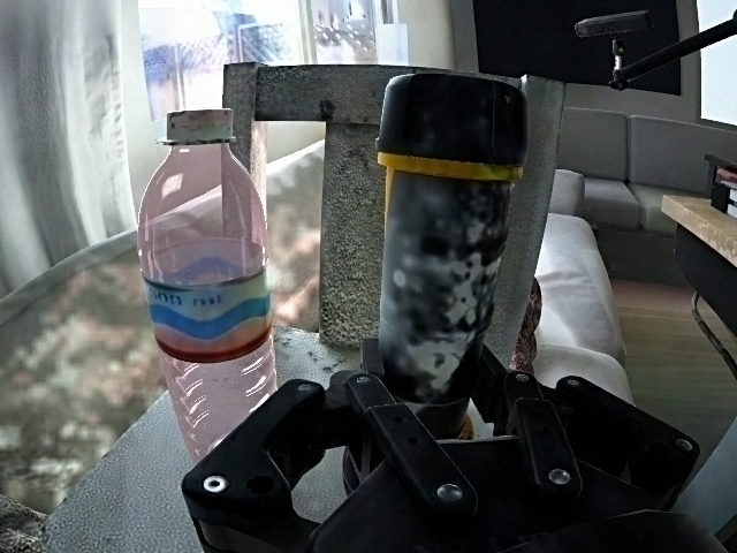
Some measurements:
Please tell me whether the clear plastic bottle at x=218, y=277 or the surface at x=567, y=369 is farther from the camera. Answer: surface at x=567, y=369
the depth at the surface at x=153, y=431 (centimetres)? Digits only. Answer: 22.0
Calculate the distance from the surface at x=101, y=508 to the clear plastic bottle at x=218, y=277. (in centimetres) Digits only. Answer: 16.6
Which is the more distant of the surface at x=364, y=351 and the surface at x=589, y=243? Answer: surface at x=589, y=243
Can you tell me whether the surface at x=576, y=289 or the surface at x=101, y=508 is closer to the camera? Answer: surface at x=101, y=508
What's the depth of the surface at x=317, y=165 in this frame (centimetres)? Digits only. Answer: 79.9
